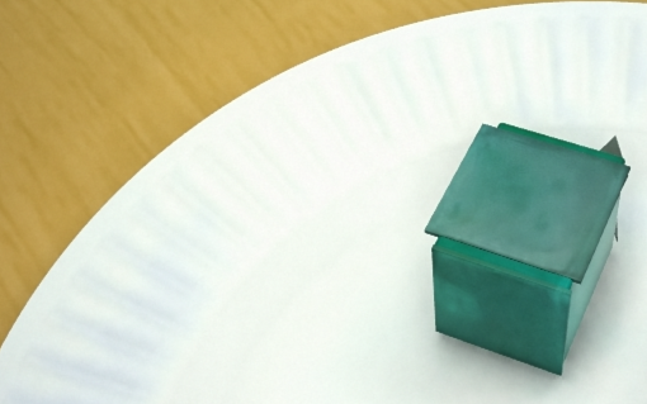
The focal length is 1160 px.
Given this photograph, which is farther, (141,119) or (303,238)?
(141,119)

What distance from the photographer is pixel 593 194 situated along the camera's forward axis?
0.21 meters

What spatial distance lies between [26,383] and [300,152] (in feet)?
0.24

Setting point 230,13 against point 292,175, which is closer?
point 292,175

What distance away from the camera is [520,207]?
0.21 metres

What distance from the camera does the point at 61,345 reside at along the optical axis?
0.22 metres

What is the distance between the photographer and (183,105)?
27.8cm

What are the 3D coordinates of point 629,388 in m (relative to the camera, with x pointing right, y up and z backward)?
(0.058, -0.035, -0.217)

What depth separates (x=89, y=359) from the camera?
0.716ft

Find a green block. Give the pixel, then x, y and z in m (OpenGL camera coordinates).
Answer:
[535,243], at (0.037, -0.007, -0.203)

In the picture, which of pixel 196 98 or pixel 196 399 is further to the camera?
pixel 196 98

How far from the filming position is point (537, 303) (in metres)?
0.20

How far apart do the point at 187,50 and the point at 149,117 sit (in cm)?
2.3

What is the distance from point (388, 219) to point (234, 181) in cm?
3.3

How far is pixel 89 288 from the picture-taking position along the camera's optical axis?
0.23 m

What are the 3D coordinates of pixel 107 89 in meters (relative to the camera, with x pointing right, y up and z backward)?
(-0.052, 0.027, -0.284)

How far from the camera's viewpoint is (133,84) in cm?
28.4

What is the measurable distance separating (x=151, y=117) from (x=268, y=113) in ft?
0.12
